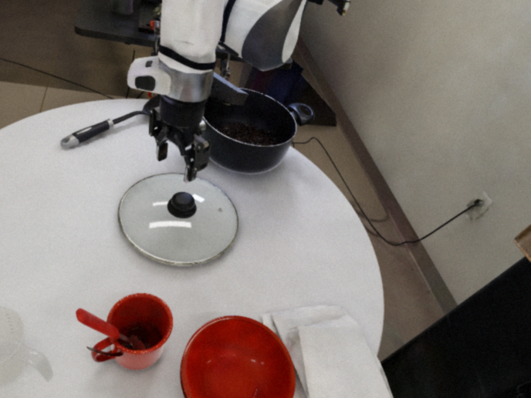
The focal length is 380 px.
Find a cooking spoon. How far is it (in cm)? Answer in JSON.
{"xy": [98, 129], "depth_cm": 87.7}
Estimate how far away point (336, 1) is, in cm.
112.3
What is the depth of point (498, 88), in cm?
151.0
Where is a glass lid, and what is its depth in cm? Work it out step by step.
Position in the image: (180, 218)
Endpoints: (118, 205), (237, 233)
Span in the image = sqrt((237 - 118)^2 + (233 - 205)^2) = 122 px
True span ≈ 24.6 cm
Distance = focal length * true span / span in the image = 380 * 24.6 / 122 = 76.6 cm
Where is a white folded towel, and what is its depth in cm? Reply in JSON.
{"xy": [352, 381], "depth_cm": 59.2}
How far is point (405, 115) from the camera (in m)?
2.025
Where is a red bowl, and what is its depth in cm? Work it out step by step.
Position in the image: (218, 375)
Endpoints: (181, 375), (294, 375)
Span in the image = 294 - 181 = 113 px
True span ≈ 16.1 cm
Distance = focal length * true span / span in the image = 380 * 16.1 / 113 = 54.1 cm
